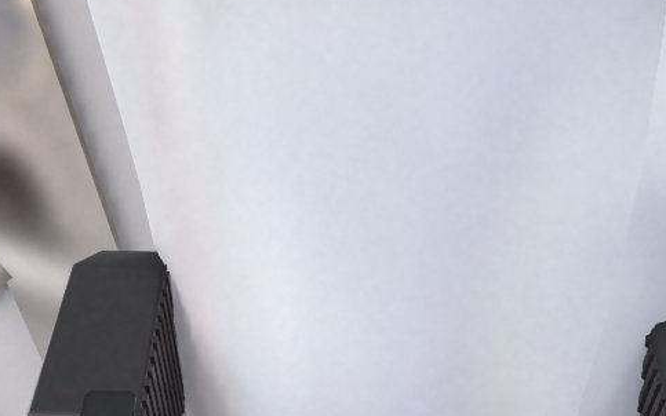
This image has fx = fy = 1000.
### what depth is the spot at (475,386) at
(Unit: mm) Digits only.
77

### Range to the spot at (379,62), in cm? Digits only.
7.0

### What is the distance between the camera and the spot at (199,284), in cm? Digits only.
8.0

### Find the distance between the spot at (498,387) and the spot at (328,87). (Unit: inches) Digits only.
1.1

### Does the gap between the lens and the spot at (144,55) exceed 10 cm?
no

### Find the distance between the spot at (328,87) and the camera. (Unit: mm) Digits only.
70

